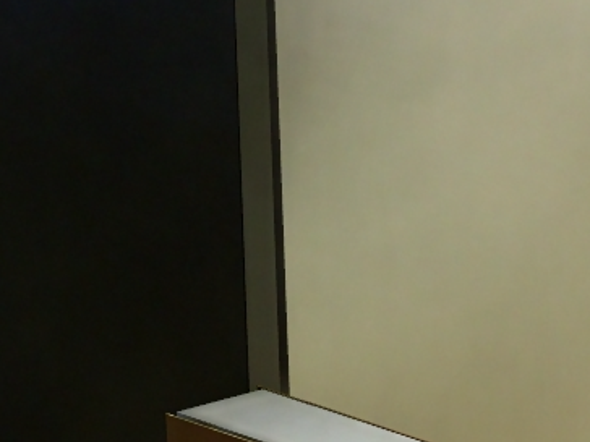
### Find the distance between the spot at pixel (509,195) and the camera. (Unit: m)
2.09 meters

### How distant is the spot at pixel (509,195) from the spot at pixel (323,15)? (Unit: m)
0.13 meters

### What distance is the spot at pixel (85,62) from the camera at? (Unit: m)
2.03 meters

### Give the depth of the spot at pixel (149,329) relative to the camera. (Unit: m)
2.04 meters

### What's the straight distance from the spot at pixel (440,350) over to the spot at pixel (277,313)? (Unit: m)
0.08 meters

### I'd like the distance from the camera to the spot at pixel (323,15). (Unit: m)
2.00 meters

### Taking 1 meter as the threshold, is the spot at pixel (440,350) beyond it from the camera?
yep

